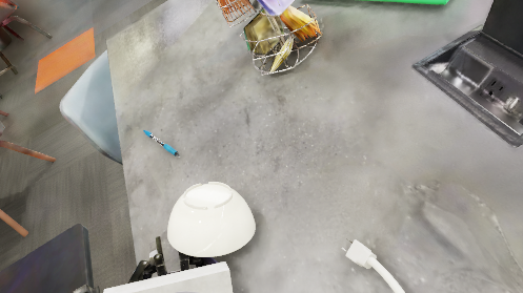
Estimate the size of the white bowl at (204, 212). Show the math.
Physical size ≈ 12.2 cm
Edges: (169, 219), (254, 219)
Apparent size = 254 − 169 = 85 px
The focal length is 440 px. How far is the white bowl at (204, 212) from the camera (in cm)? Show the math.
Depth = focal length × physical size / apparent size = 440 × 12.2 / 85 = 63.2 cm
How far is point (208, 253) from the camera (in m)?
0.604
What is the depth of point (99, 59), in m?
1.459
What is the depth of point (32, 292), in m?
0.810
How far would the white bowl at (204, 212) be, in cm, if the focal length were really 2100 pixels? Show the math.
Depth = focal length × physical size / apparent size = 2100 × 12.2 / 85 = 301.4 cm
